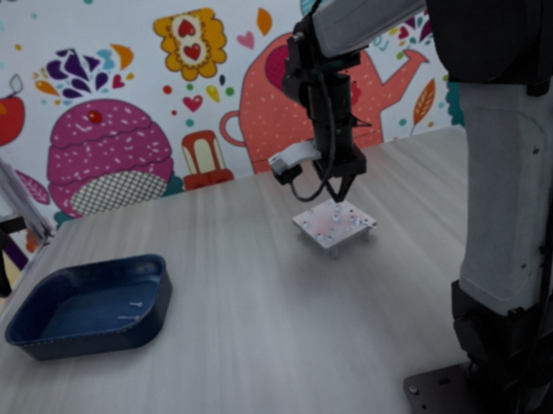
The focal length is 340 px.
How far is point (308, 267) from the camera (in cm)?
60.8
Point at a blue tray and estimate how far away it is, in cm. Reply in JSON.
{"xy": [53, 314], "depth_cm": 63.6}
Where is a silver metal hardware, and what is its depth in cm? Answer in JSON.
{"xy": [315, 222], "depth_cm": 64.4}
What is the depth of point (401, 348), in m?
0.46
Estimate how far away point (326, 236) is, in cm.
60.7
